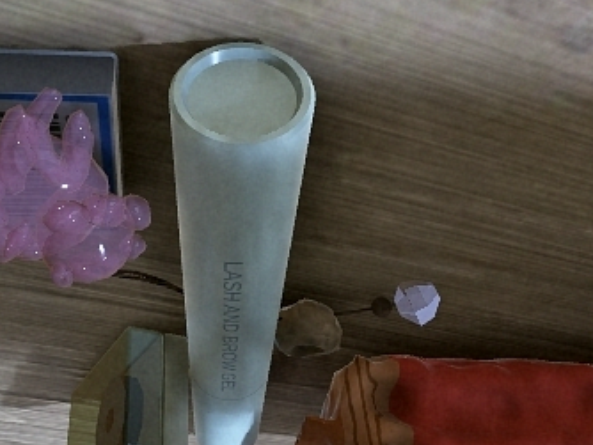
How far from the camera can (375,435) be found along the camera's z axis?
0.473 feet

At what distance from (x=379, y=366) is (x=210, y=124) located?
0.081 m

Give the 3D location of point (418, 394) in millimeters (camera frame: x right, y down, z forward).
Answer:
(22, 32, 152)

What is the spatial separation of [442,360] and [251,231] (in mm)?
75

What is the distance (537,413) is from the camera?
0.157 m

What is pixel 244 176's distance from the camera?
8.7 cm

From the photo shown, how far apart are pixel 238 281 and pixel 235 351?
23 millimetres

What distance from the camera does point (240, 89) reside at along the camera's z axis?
0.292 feet

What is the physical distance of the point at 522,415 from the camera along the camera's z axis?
156 millimetres

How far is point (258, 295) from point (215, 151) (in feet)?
0.109

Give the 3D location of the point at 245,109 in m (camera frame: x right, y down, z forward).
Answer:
(-0.006, -0.013, 0.088)

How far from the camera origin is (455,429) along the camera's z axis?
5.92 inches

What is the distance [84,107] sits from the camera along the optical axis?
89 mm

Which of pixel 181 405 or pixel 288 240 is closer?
pixel 288 240

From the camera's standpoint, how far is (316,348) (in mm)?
145
